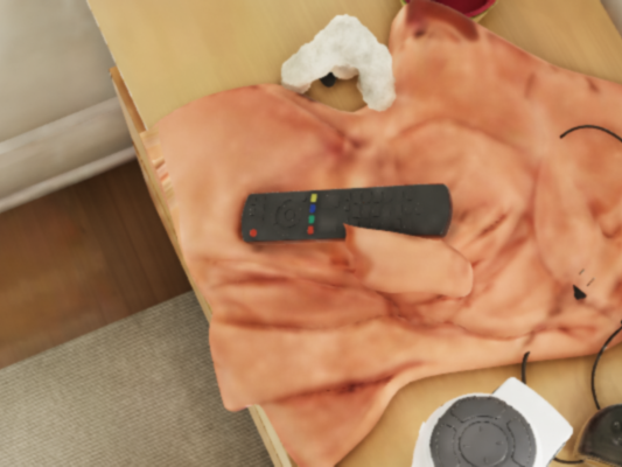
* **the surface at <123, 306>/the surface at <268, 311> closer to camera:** surface at <268, 311>
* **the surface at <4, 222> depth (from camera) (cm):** 226
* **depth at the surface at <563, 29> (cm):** 152
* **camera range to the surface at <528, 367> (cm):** 141
